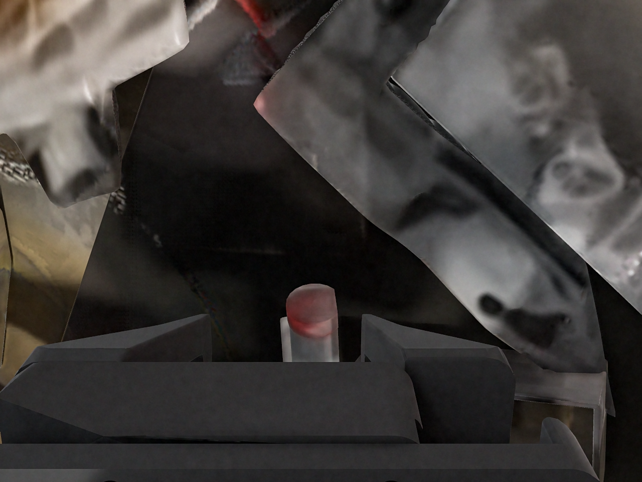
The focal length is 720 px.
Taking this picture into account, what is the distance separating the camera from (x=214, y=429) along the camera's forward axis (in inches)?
4.44

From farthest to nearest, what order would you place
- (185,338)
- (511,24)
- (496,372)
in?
1. (511,24)
2. (185,338)
3. (496,372)

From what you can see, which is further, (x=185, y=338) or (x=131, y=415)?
(x=185, y=338)

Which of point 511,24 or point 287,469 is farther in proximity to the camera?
point 511,24

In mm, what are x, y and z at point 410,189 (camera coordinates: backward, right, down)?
(-214, 27, -15)

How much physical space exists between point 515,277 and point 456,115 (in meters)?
0.052

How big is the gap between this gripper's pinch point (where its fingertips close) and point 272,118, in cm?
6.4

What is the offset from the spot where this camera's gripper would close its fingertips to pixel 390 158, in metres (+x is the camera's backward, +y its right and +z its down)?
(-0.007, 0.031, -0.052)

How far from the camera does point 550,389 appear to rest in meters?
0.215

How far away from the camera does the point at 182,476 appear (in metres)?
0.102

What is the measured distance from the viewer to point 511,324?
223 mm

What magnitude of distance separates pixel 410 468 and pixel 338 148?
12.6 cm

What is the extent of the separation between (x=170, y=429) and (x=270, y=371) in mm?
20

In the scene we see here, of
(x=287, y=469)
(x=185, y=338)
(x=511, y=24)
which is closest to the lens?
(x=287, y=469)

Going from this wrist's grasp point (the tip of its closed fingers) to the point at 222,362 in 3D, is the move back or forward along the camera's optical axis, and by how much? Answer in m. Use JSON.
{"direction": "back", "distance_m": 0.082}

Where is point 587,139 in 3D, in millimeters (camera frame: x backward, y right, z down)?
(-199, 74, -28)

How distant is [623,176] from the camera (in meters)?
0.199

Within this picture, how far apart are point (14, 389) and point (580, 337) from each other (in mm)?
165

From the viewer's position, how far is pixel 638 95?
192mm

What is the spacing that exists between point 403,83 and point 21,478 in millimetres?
150

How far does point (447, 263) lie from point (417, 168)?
1.25 inches

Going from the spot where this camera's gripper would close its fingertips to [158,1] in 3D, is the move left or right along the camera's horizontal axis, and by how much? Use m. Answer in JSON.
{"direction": "left", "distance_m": 0.035}

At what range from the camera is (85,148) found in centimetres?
21.6

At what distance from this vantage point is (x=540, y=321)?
0.719ft

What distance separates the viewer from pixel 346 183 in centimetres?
21.6

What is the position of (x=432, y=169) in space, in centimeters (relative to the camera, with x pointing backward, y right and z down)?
(-21.4, 3.3, -2.1)

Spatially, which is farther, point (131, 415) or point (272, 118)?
point (272, 118)
